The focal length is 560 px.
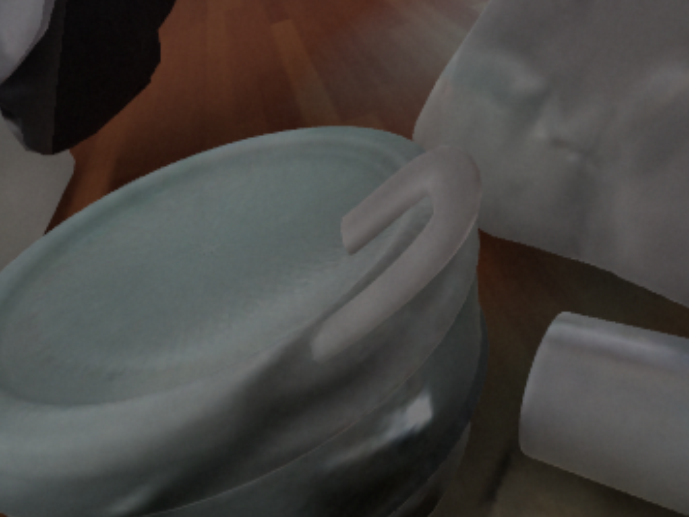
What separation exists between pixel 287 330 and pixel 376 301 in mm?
34

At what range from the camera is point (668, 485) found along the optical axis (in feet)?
0.482

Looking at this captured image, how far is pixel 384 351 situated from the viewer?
0.408ft

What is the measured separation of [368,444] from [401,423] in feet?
0.034

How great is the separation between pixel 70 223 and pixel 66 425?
3.51 inches

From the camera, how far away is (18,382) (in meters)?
0.127

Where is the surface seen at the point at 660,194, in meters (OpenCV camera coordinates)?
(0.088, -0.018, 0.164)

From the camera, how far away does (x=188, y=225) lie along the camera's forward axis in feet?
0.558

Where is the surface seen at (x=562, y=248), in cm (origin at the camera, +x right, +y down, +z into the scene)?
(7.4, -0.3, 19.9)

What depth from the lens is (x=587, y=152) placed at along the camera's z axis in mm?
194

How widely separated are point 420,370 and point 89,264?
0.335 ft

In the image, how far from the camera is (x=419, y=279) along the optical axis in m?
0.094

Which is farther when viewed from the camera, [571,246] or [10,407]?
[571,246]

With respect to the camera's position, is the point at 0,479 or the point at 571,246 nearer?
the point at 0,479

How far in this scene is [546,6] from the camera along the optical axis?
237 millimetres

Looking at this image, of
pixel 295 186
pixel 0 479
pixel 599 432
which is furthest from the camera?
pixel 295 186

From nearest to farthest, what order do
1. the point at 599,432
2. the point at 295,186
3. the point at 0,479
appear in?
1. the point at 0,479
2. the point at 599,432
3. the point at 295,186

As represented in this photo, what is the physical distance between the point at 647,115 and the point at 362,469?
0.135 metres

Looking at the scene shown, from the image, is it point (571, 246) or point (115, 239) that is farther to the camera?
point (571, 246)

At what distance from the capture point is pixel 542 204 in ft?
0.657

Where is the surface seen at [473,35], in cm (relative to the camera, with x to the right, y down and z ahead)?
(6.0, -10.5, 27.1)

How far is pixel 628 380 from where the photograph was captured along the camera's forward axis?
6.09 inches

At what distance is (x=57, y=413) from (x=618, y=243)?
15.6 centimetres
